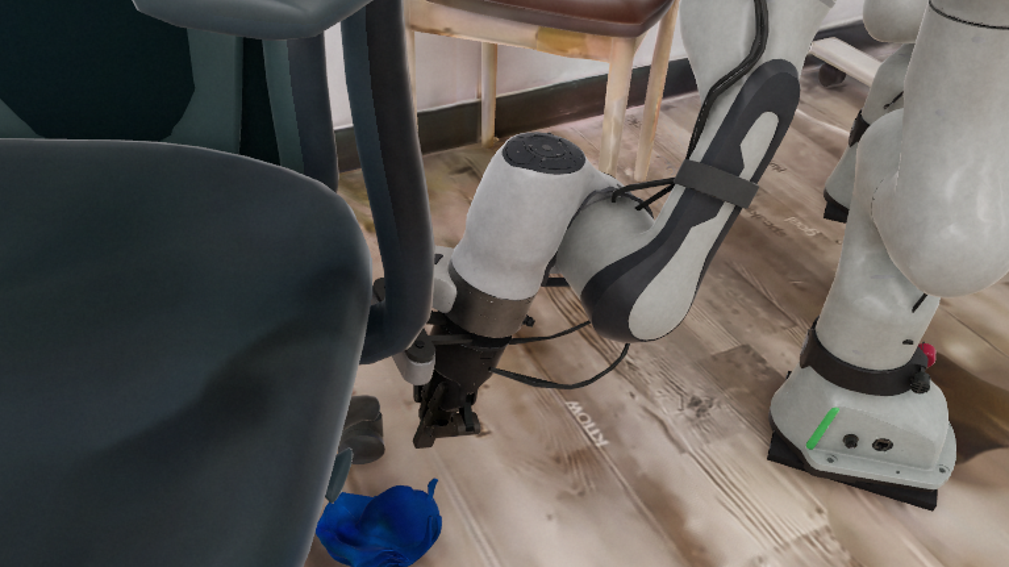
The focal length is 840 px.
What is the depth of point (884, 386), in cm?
96.1
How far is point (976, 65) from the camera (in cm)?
71.2
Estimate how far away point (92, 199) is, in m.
0.622
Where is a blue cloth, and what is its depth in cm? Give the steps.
Position in the image: (412, 521)
Edges: (321, 542), (441, 523)
Apparent size = √((441 - 321)² + (542 - 523)²) = 121 px
Real size ≈ 13.5 cm
Depth = focal length · real size / apparent size = 840 · 13.5 / 121 = 93.7 cm
